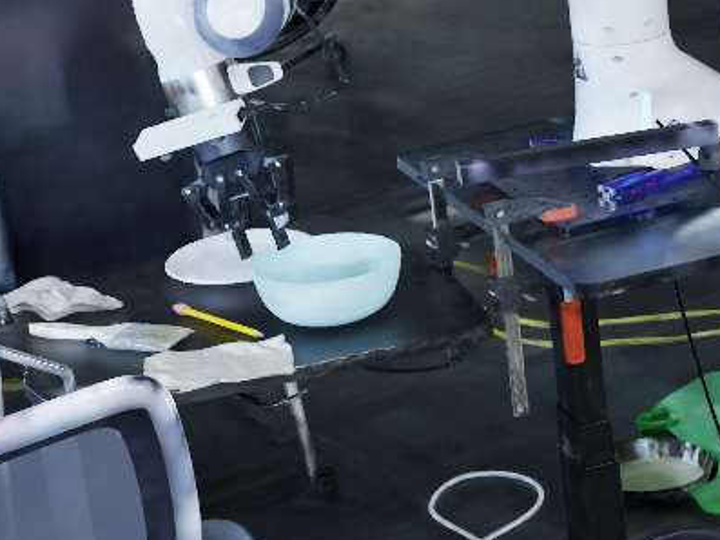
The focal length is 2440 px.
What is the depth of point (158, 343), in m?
2.75
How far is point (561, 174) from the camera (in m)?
2.87
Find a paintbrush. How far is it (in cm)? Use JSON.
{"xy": [138, 341], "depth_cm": 275.8}
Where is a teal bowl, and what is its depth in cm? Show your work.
Position in the image: (314, 278)
Edge pixels: (254, 279), (396, 279)
Size in pixels = 396 - 254 = 142 px
Real size ≈ 15.9 cm
Distance = focal length · real size / size in pixels = 2440 · 15.9 / 142 = 273.2 cm
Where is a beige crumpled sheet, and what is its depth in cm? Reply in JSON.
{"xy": [58, 301], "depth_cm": 289.9}
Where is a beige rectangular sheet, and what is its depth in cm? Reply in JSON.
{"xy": [274, 356], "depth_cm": 267.0}
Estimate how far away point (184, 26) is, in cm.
272.4
